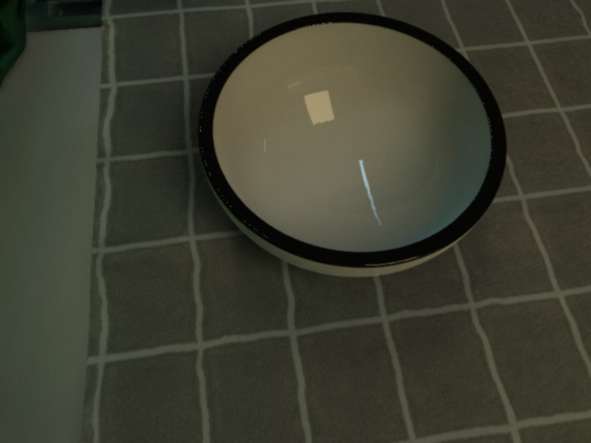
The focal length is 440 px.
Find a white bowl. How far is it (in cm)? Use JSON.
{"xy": [342, 128], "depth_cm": 21.1}
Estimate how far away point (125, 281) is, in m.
0.19
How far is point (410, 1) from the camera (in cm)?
26.5
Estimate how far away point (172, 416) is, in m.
0.17
